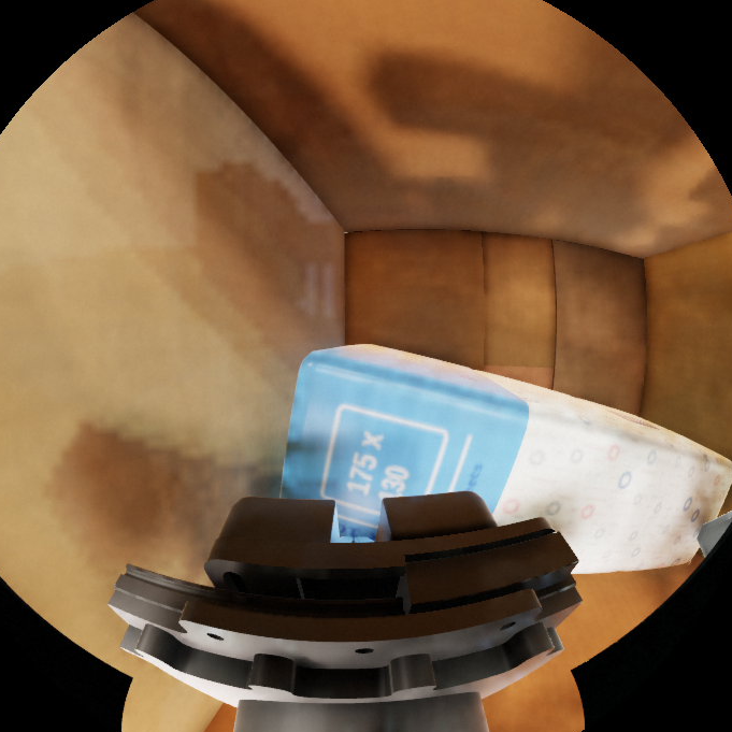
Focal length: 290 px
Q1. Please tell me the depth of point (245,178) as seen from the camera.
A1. 9.5 cm

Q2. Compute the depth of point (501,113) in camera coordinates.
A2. 8.3 cm

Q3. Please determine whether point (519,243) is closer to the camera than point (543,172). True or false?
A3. False

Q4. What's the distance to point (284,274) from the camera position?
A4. 13.9 cm

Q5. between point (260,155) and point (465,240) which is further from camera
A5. Point (465,240)

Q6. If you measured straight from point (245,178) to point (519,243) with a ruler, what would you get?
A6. 24.1 cm

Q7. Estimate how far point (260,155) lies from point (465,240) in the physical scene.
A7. 19.4 cm

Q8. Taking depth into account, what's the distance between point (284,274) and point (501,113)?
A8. 13.0 cm

